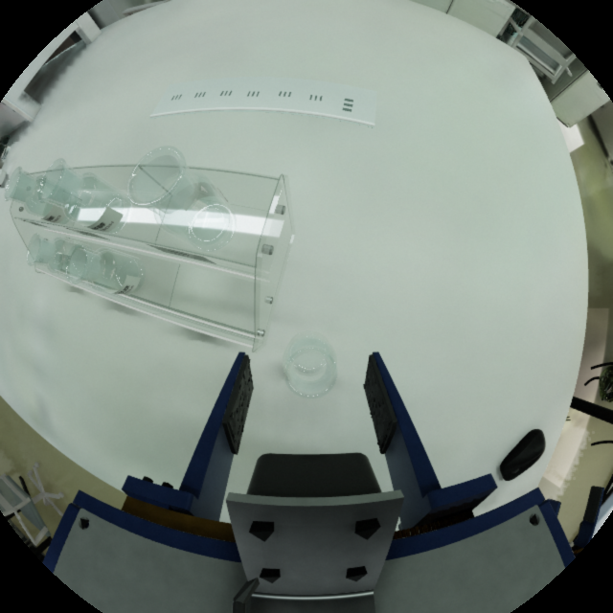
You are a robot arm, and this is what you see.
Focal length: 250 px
Of the black wireless computer mouse at <515, 458> and the clear reagent bottle at <79, 261>, is the latter farther from the camera?
no
Of the surface at <399, 446> and the surface at <278, 586>, is the latter farther from the camera?
no
Of the surface at <536, 435> and the surface at <243, 367>, is the latter farther from the camera?
no
Of the surface at <283, 543> and the surface at <520, 459>, is the latter farther from the camera?
yes
How far is the surface at <404, 540> from me, looking through this camera (mm)? Just the number.
42
What's the distance between the clear reagent bottle at <79, 261> and the surface at <243, 367> (mm)? Just the number.
196
